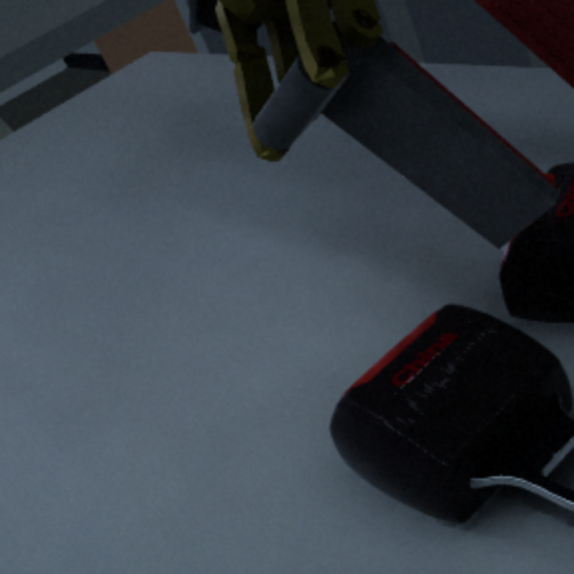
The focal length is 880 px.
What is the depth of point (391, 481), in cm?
22.2
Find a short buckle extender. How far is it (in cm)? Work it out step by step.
Position in the image: (451, 435)
Endpoints: (449, 522), (568, 378)
Size in the image = sqrt((568 - 449)^2 + (522 - 378)^2) = 187 px
Real size ≈ 4.8 cm
Depth = focal length * real size / size in the image = 880 * 4.8 / 187 = 22.6 cm
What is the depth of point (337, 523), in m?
0.235
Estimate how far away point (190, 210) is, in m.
0.446
